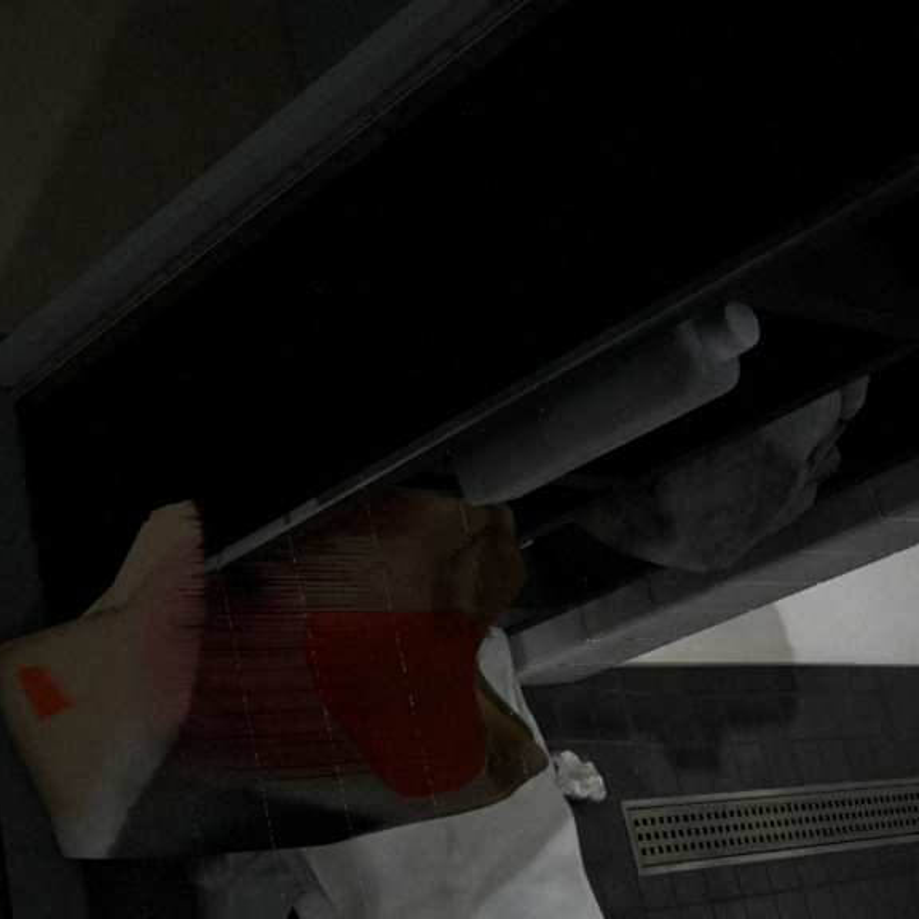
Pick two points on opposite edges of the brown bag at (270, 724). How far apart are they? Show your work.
True size ~ 19.8 cm
Edge pixels: (251, 560), (285, 848)
Size in the image = sqrt((285 - 251)**2 + (848 - 560)**2) = 290 px
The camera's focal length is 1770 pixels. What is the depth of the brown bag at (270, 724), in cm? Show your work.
Distance = focal length * true size / size in the image = 1770 * 19.8 / 290 = 120.8 cm
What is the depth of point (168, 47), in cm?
178.5
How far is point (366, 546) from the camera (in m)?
1.173
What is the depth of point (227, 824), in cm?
122.0
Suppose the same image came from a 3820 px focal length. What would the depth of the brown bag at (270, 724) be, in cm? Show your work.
Distance = focal length * true size / size in the image = 3820 * 19.8 / 290 = 260.8 cm
